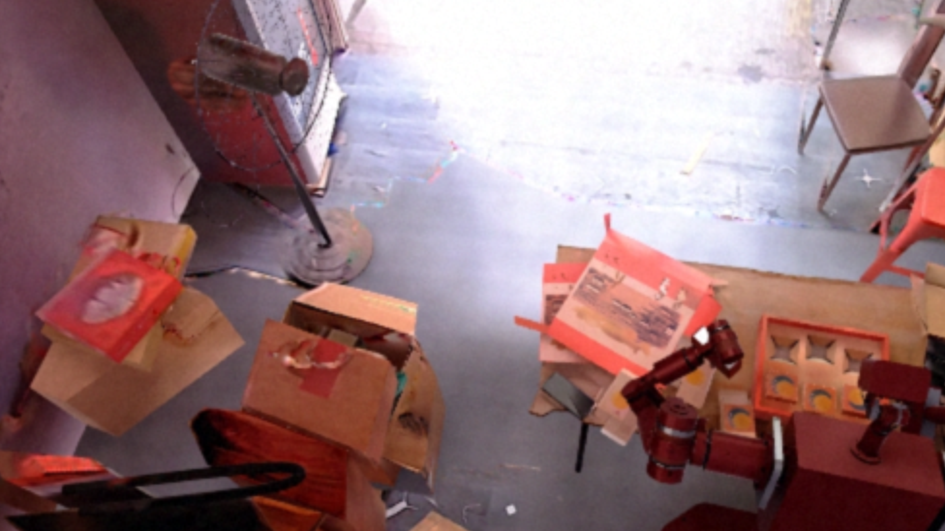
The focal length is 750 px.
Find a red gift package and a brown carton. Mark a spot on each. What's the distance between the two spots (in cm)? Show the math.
Red gift package: at (138, 311), depth ≈ 268.0 cm
Brown carton: at (417, 419), depth ≈ 264.6 cm
Gap in the image plane ≈ 107.2 cm
Depth gap = 268.0 - 264.6 = 3.4 cm
Distance = √(gap in the image plane² + depth gap²) = √(107.2² + 3.4²) = 107.3 cm
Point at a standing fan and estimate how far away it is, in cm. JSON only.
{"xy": [258, 68], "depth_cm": 234.2}
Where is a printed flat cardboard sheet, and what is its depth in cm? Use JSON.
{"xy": [614, 320], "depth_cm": 232.0}
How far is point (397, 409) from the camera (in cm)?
260.3
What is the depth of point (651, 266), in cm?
240.8
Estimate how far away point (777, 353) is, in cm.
226.4
